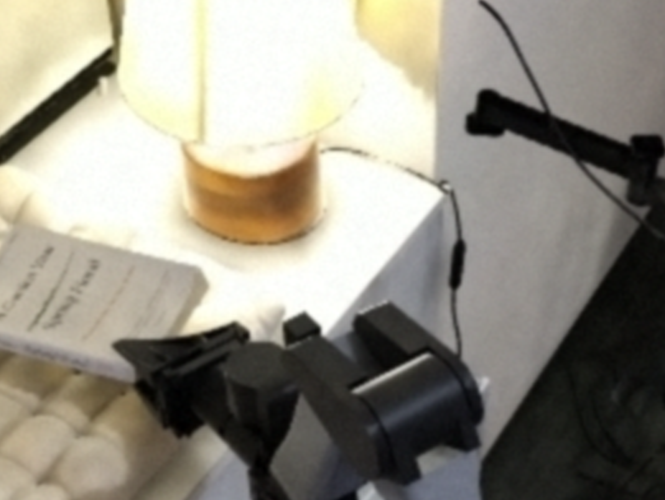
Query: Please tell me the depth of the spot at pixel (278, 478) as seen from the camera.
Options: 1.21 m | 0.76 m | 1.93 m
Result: 1.21 m
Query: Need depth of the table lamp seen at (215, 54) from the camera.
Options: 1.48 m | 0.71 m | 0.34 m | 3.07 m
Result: 1.48 m
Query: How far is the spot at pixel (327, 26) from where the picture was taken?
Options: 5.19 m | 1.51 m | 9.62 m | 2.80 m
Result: 1.51 m
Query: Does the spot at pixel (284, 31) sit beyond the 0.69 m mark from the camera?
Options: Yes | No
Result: Yes
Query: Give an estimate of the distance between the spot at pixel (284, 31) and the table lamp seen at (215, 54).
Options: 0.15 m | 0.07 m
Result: 0.07 m
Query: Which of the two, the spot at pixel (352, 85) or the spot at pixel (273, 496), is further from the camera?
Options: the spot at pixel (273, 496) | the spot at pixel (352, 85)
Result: the spot at pixel (352, 85)
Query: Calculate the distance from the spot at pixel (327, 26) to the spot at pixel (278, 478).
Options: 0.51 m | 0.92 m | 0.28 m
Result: 0.51 m
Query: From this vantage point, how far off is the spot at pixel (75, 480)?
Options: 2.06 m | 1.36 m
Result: 1.36 m
